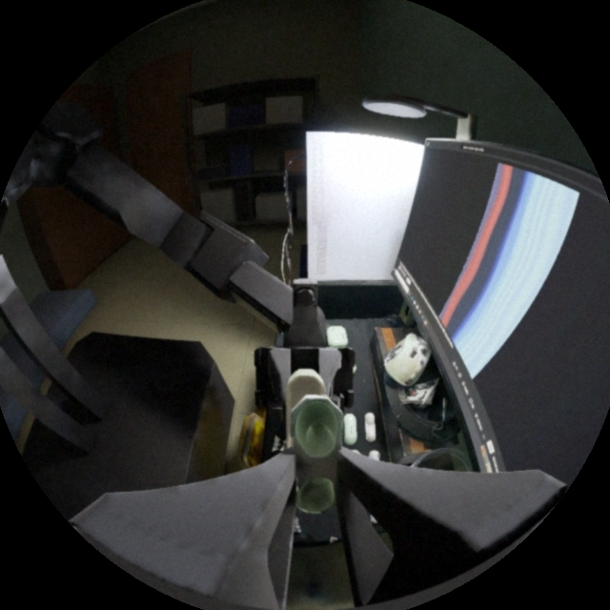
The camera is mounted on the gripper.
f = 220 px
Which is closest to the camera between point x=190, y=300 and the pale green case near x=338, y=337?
the pale green case near x=338, y=337

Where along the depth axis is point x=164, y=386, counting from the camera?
16.5in

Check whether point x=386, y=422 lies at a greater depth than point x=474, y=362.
yes

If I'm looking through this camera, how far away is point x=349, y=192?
16.2in

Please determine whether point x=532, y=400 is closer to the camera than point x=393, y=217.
yes

